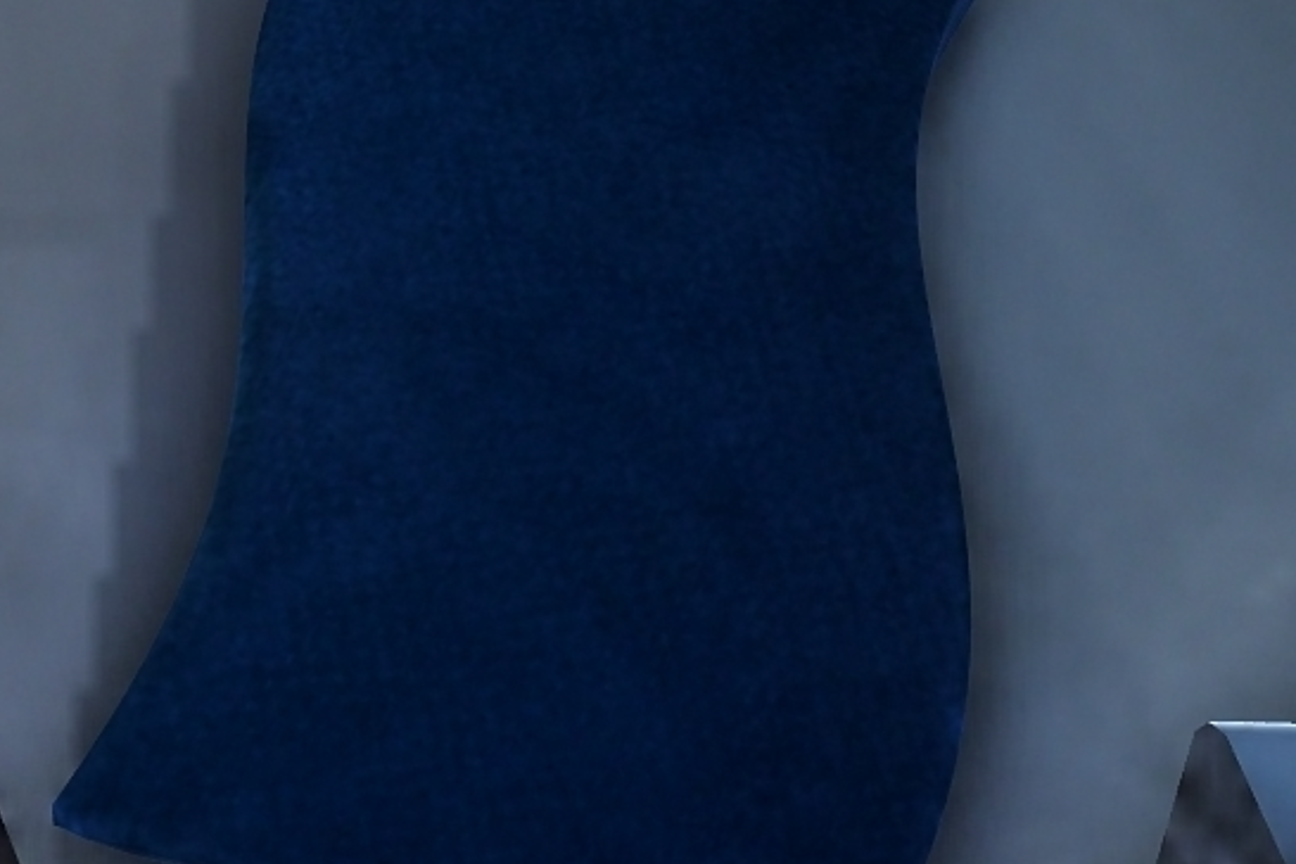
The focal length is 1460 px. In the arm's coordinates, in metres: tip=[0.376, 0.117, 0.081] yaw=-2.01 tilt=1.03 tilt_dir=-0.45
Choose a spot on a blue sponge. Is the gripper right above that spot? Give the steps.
Blue sponge: at (682, 376)
Spot straight below the gripper: (591, 771)
Gap right in the image ≈ 0.008 m
Gap up in the image ≈ 0.033 m
Image right, in the arm's axes = (cos(yaw), sin(yaw)) = (cos(-2.01), sin(-2.01)) = (-0.425, -0.905)
Image up, in the arm's axes = (-sin(yaw), cos(yaw)) = (0.905, -0.425)
Move = gap right * image right + gap up * image up = 0.008 * (-0.425, -0.905) + 0.033 * (0.905, -0.425) = (0.026, -0.021) m
New position = tip + move = (0.376, 0.117) + (0.026, -0.021) = (0.402, 0.096) m
Length of the move = sqrt(0.026^2 + (-0.021)^2) = 0.033 m
Lined up (within 0.02 m)? 0.033 >= 0.02, so no
